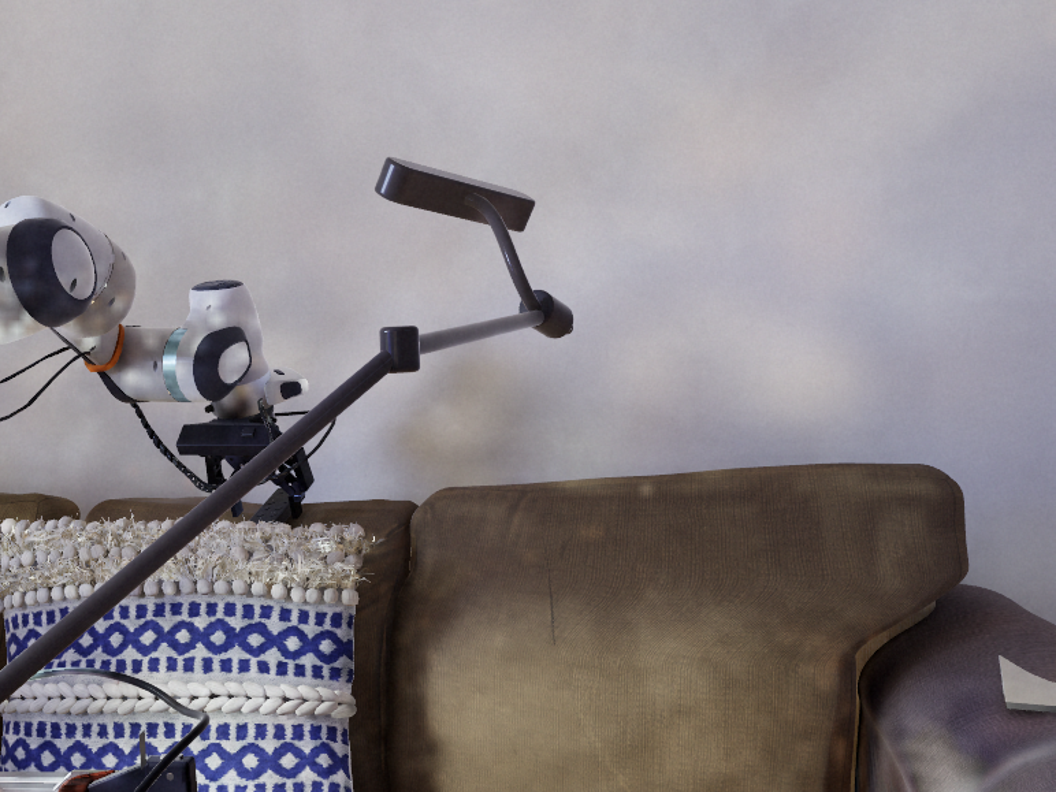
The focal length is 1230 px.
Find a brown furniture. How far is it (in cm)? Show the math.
Pixel: (513, 670)
Edge pixels: (390, 653), (856, 662)
Size in pixels = √((856 − 390)² + (662 − 653)²) = 466 px
Physical size ≈ 55.4 cm
Distance = focal length × physical size ÷ size in pixels = 1230 × 55.4 ÷ 466 = 146.2 cm
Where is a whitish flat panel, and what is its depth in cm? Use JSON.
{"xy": [1037, 688], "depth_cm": 125.7}
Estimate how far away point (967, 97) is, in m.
1.710
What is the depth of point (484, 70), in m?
1.869
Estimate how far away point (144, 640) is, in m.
1.463
